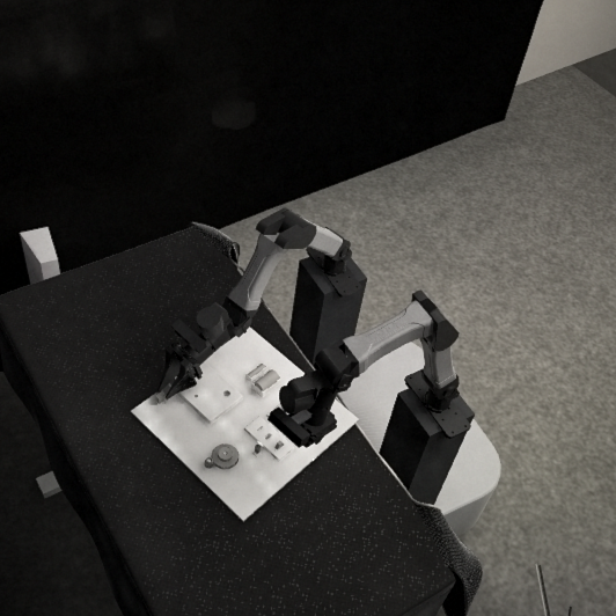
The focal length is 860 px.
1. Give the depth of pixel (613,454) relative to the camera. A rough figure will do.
Approximately 304 cm.
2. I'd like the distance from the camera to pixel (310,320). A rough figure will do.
Depth: 247 cm.
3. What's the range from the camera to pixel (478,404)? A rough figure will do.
312 cm.
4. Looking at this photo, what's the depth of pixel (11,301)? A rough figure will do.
Roughly 220 cm from the viewpoint.
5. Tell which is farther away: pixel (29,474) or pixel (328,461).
Pixel (29,474) is the more distant one.
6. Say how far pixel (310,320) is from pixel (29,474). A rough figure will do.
Somewhere around 107 cm.
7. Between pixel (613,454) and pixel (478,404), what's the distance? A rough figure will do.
Straight line: 50 cm.
